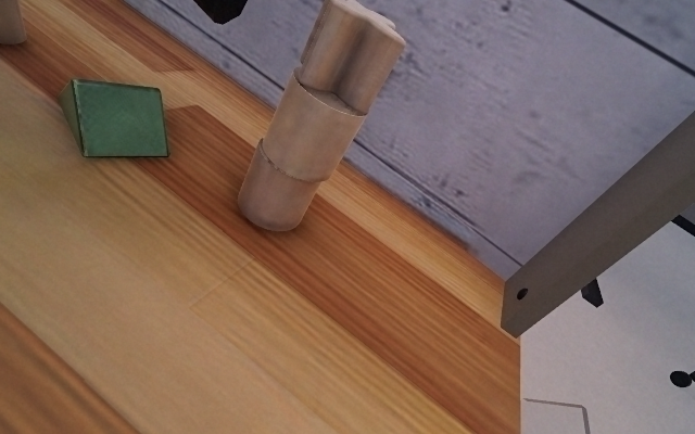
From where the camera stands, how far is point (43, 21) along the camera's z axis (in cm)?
18.6

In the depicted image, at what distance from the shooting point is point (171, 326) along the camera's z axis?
0.102 m

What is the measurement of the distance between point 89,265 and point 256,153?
0.063m

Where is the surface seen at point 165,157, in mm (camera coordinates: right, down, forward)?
(-76, -25, 152)

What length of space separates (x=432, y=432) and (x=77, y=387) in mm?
98

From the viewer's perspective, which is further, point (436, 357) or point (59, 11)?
point (59, 11)

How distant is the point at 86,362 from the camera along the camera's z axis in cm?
8.6

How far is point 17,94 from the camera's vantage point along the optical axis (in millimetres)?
140

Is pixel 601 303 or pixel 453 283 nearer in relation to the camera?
pixel 453 283

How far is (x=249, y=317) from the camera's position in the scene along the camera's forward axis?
11.5 centimetres

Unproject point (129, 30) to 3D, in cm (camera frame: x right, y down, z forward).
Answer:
(-13.2, -11.2, 22.1)

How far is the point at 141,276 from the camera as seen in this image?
0.357 feet

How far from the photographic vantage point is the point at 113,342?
0.302ft

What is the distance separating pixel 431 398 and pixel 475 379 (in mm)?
26

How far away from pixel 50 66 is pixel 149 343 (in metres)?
0.143

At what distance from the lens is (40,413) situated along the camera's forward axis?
76mm

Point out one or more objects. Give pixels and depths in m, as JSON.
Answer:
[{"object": "green block", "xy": [95, 119], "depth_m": 0.133}, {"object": "plain wooden cross-shaped block", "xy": [354, 42], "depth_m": 0.111}, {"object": "plain wooden cylinder", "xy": [321, 136], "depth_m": 0.120}]

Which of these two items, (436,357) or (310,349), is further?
(436,357)
